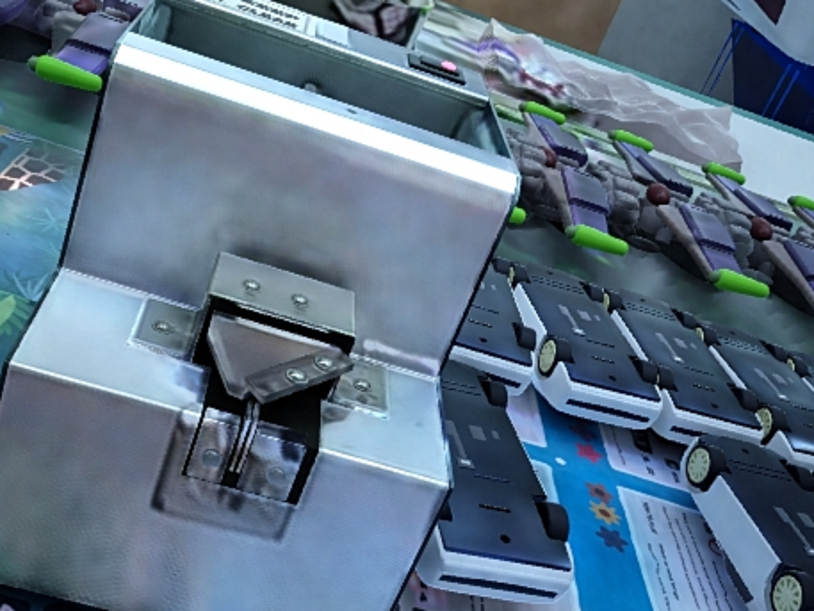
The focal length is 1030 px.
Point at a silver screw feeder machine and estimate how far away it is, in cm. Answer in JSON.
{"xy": [255, 408], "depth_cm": 27.2}
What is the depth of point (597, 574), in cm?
39.9
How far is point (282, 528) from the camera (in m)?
0.284
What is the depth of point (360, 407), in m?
0.294
